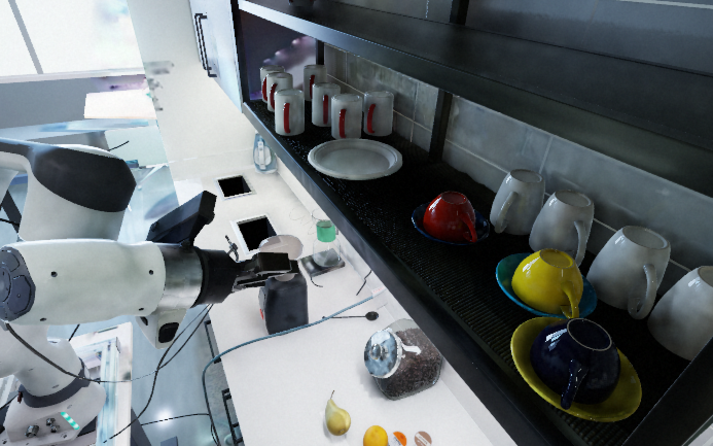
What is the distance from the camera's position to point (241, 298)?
4.717 ft

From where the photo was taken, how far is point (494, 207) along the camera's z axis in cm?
70.2

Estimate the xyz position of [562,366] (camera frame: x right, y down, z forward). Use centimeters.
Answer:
(22.3, 15.5, 41.3)

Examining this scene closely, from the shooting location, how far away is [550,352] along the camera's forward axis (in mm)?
425

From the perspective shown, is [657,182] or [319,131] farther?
[319,131]

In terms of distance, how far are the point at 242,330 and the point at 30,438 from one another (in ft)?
1.880

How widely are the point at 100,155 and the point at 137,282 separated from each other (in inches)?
6.02

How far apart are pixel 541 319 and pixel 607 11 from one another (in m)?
0.450

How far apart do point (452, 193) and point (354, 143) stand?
1.254 ft

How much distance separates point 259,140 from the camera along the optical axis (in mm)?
2183

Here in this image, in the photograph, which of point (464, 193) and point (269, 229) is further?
point (269, 229)

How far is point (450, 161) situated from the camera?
0.925m

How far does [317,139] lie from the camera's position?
1033 mm

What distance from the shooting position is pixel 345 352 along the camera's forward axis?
4.104 feet

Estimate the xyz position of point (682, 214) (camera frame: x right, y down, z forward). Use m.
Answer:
(0.451, -0.012, 0.524)

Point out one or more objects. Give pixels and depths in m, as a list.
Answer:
- power cable [377, 297]: 1.218 m
- yellow cup [533, 277]: 0.522 m

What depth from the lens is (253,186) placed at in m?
2.158

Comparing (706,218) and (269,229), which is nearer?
(706,218)
